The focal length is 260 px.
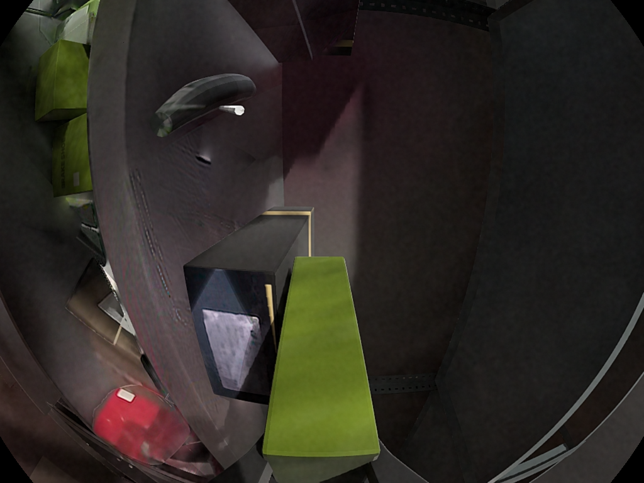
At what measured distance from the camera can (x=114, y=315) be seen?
42.2 cm

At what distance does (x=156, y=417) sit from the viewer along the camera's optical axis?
41.0cm

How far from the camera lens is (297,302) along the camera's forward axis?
5.20 inches

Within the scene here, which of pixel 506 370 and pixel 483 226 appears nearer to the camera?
pixel 506 370

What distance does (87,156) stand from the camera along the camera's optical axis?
250 mm

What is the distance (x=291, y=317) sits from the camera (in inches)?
4.75

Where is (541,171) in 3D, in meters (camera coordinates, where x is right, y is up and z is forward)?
(0.369, 0.118, 0.316)

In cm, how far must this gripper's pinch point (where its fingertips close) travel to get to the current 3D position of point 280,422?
4.0

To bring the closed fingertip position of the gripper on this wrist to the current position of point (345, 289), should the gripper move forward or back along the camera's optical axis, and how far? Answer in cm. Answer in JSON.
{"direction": "forward", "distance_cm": 4.7}

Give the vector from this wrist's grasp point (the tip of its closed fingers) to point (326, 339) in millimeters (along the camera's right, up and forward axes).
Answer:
(3, 40, 10)

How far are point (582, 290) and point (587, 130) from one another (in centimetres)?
22.2

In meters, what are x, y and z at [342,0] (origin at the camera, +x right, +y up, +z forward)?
(0.020, 0.236, 0.176)

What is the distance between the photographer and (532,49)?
0.257 m

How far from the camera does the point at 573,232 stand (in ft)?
0.815

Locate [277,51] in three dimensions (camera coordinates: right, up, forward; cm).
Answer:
(-6.6, 28.0, 30.8)

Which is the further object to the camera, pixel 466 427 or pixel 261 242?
pixel 466 427

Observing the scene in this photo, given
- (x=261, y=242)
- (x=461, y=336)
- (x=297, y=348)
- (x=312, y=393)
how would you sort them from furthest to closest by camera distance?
(x=461, y=336)
(x=261, y=242)
(x=297, y=348)
(x=312, y=393)

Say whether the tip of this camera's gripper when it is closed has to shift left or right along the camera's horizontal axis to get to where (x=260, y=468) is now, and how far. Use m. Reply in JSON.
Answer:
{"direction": "left", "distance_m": 0.017}

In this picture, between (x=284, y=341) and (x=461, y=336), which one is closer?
(x=284, y=341)

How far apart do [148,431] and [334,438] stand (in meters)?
0.616

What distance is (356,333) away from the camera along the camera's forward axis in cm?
11.0

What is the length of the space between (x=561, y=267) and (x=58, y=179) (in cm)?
81.0

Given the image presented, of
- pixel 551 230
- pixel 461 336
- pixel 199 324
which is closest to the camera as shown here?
pixel 199 324

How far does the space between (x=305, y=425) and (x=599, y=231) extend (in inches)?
15.53

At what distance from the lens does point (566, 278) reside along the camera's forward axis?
259 mm

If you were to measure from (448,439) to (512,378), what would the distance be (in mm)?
364

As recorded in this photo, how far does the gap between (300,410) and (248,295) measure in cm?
9.3
